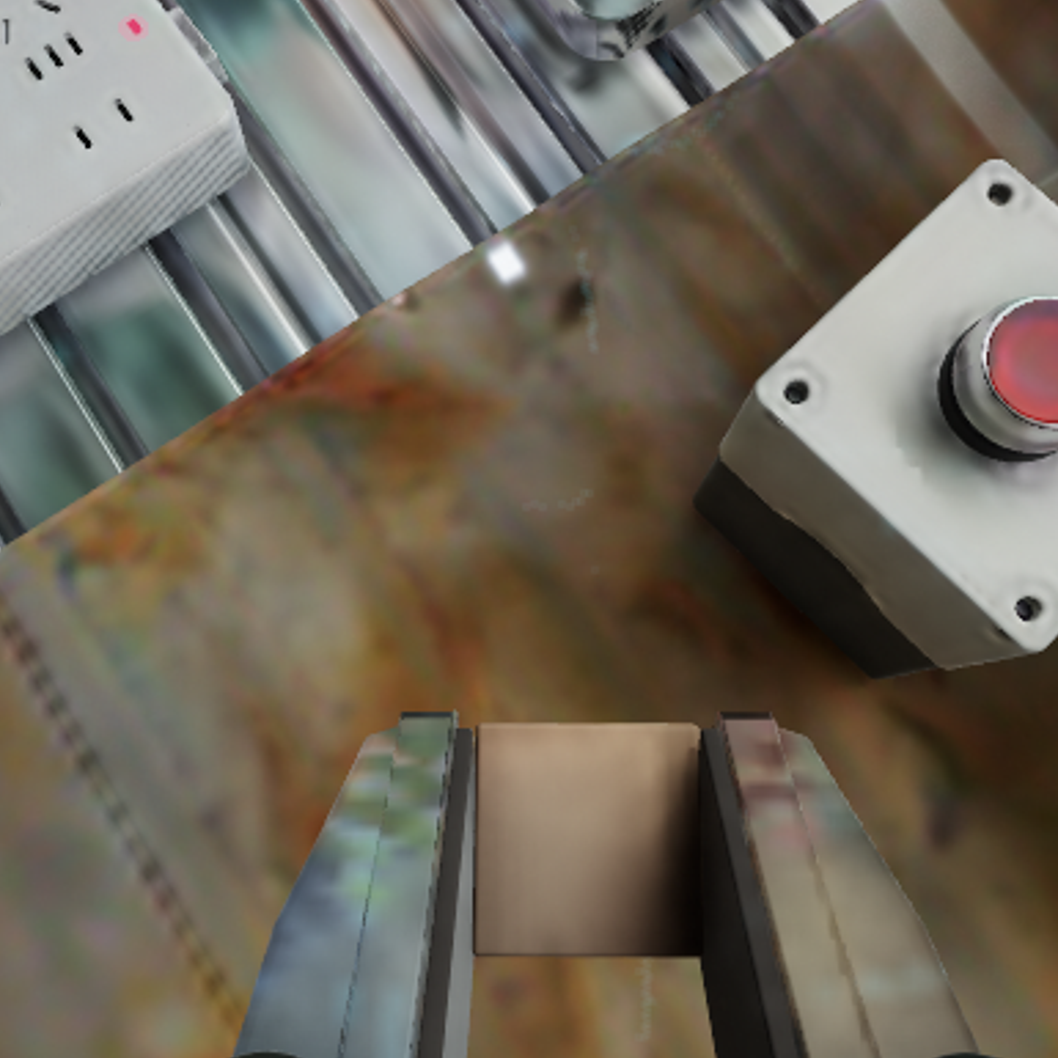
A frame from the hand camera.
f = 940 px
From this photo, how wide is the small wooden cube seen at (x=548, y=817) in m?
=> 0.019
How far do you reckon the small wooden cube seen at (x=548, y=817) is from the white power strip seen at (x=31, y=92) in m?
=> 0.270
